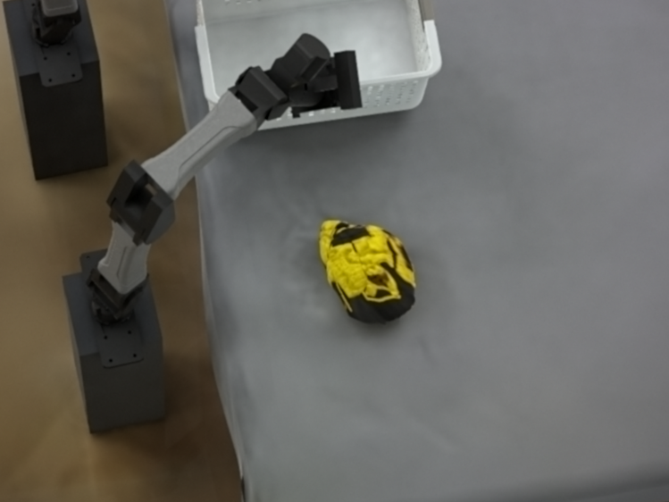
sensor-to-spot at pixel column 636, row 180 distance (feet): 15.3
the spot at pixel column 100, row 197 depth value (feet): 17.1
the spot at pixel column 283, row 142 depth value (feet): 15.3
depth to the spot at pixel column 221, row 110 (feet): 13.7
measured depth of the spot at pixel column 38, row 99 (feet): 15.7
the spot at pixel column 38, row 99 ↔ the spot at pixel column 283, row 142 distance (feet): 1.5
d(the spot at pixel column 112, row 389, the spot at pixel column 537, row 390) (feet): 2.5
